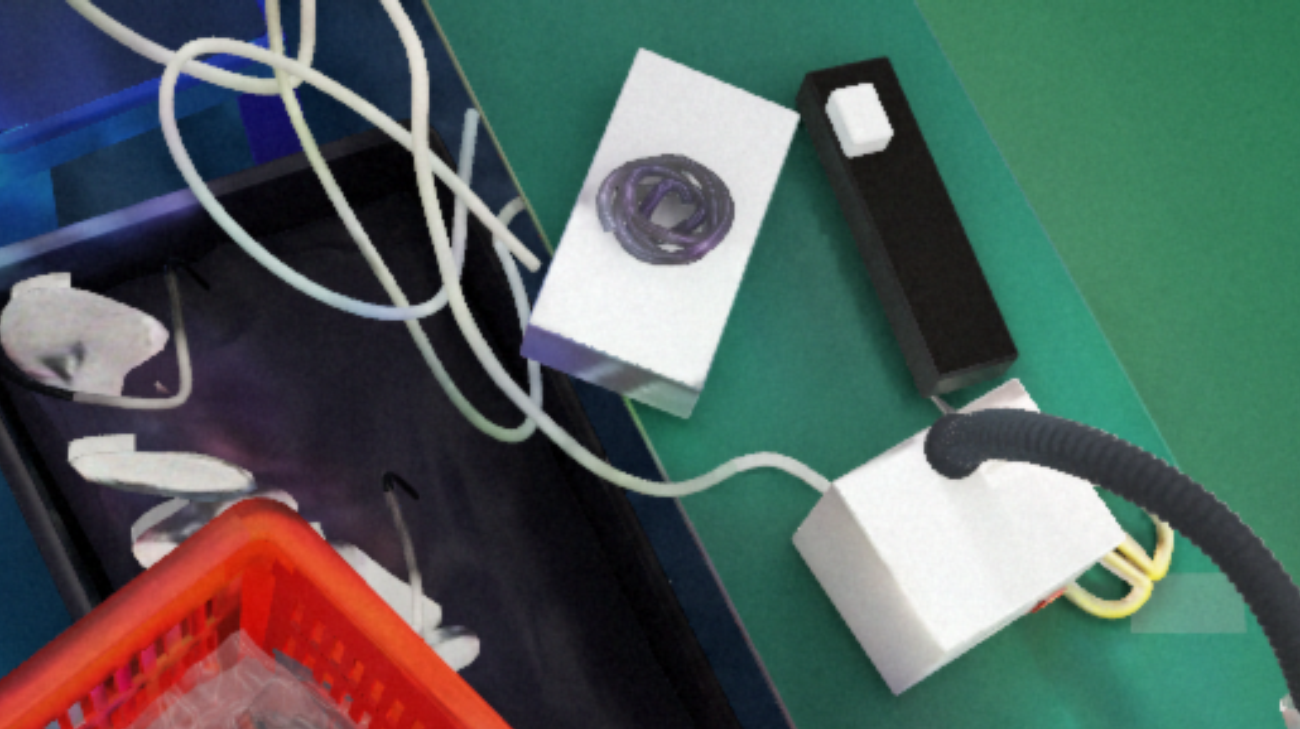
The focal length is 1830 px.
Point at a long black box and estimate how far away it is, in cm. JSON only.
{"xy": [882, 134], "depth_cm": 128.1}
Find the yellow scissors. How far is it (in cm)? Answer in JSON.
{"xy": [1134, 573], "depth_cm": 128.4}
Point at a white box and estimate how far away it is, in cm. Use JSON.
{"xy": [930, 505], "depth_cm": 114.5}
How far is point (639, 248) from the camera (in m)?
1.186
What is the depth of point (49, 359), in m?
1.513
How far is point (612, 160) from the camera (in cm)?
122.9
